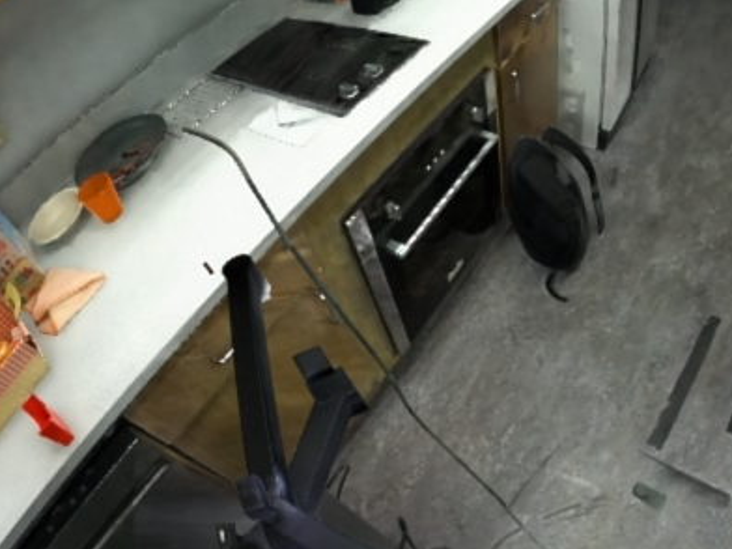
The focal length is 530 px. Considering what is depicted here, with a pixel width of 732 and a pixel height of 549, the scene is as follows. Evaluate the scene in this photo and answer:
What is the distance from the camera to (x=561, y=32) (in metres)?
1.648

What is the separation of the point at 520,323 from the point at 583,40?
3.341ft

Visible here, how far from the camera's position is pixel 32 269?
35.16 inches

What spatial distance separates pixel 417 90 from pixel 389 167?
0.172m

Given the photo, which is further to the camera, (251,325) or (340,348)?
(340,348)

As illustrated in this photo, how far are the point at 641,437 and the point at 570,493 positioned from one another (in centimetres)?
26.2

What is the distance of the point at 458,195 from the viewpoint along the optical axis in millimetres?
1364

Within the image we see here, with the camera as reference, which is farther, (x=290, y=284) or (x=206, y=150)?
(x=206, y=150)

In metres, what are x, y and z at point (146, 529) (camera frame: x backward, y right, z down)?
(-0.862, -0.417, 0.482)

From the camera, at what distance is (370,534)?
0.618 metres

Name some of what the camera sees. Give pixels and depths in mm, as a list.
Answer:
- peach cloth napkin (58,294): 872 mm

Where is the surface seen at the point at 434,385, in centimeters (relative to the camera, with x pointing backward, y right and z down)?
(-157.5, 20.3, 34.0)

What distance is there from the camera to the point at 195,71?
1288 millimetres

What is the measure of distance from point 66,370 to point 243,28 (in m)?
1.023

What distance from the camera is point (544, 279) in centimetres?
169.7

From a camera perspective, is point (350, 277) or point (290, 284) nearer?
point (290, 284)

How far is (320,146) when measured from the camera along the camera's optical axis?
972 mm

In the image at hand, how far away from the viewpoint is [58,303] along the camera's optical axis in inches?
34.42
